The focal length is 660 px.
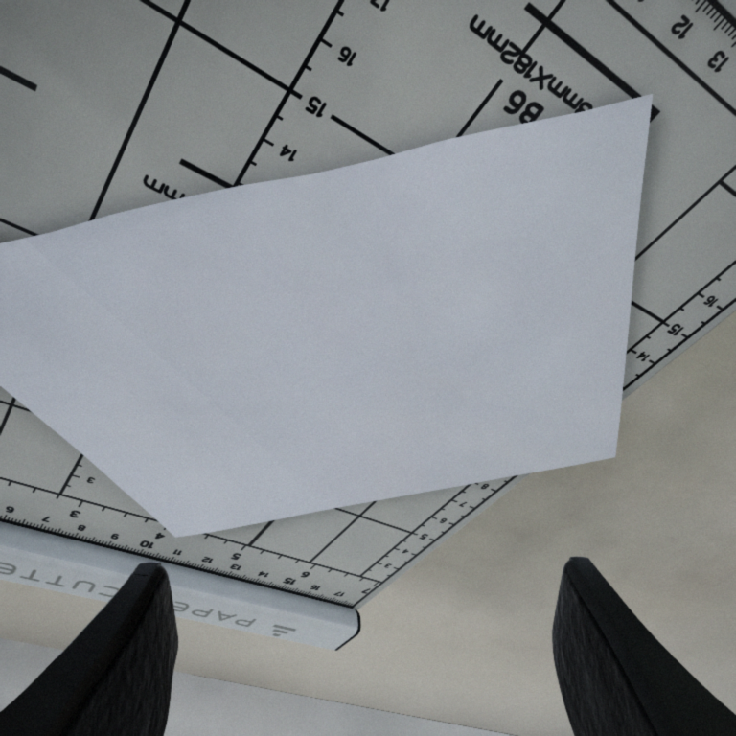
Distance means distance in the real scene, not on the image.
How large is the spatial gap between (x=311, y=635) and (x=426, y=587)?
0.09 m

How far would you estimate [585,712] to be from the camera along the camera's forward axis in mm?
114

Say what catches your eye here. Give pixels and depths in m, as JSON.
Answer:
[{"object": "white paper", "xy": [405, 379], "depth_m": 0.159}]

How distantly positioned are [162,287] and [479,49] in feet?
0.25

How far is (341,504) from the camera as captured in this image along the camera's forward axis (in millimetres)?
192

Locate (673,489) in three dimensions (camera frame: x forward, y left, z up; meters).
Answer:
(0.266, -0.124, -0.049)

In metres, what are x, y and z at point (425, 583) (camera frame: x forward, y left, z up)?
(0.301, -0.026, -0.099)

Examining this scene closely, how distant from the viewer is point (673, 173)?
0.13 m

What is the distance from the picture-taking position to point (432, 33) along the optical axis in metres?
0.11

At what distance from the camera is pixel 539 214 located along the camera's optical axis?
0.426 feet

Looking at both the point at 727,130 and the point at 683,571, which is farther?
the point at 683,571

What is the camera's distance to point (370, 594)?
234mm

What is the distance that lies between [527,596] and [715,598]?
10.3 cm

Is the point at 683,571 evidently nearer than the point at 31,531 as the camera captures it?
No

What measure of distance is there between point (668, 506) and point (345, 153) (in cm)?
22.3

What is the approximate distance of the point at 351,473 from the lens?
0.18m

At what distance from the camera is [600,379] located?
164 millimetres
